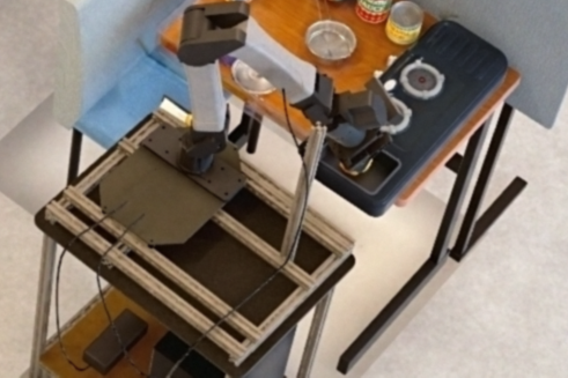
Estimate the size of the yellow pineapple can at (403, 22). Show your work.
Physical span ~ 8.5 cm
Edge pixels: (398, 43), (410, 2)
Span in pixels = sqrt((410 - 398)**2 + (43 - 2)**2) = 43 px
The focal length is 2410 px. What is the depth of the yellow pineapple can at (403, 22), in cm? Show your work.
Distance = focal length * physical span / span in pixels = 2410 * 8.5 / 43 = 476.4 cm
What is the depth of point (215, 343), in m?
4.317
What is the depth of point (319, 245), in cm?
447.2
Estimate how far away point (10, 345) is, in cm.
501.1
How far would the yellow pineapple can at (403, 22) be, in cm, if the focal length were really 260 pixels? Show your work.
Distance = focal length * physical span / span in pixels = 260 * 8.5 / 43 = 51.4 cm
